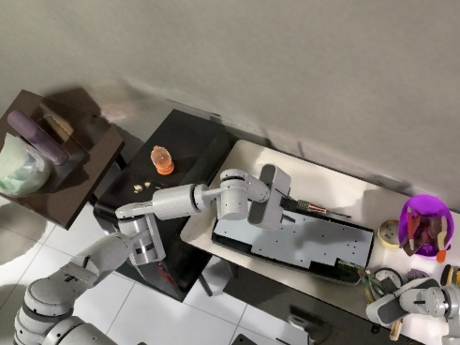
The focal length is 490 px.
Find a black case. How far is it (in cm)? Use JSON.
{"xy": [350, 269], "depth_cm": 137.1}
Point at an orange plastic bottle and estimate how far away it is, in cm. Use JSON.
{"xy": [161, 160], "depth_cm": 137.7}
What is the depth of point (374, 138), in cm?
135.9
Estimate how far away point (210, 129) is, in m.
1.51
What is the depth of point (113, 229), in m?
1.46
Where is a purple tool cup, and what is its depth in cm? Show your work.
Location: (416, 216)
Opposite edges: (399, 221), (453, 233)
Size in the image = √((453 − 399)² + (233 − 221)²) = 55 px
Physical size ≈ 14.9 cm
Distance from the camera = focal length × physical size ÷ size in the image = 490 × 14.9 ÷ 55 = 132.7 cm
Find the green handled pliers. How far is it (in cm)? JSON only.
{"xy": [364, 281], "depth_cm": 129.6}
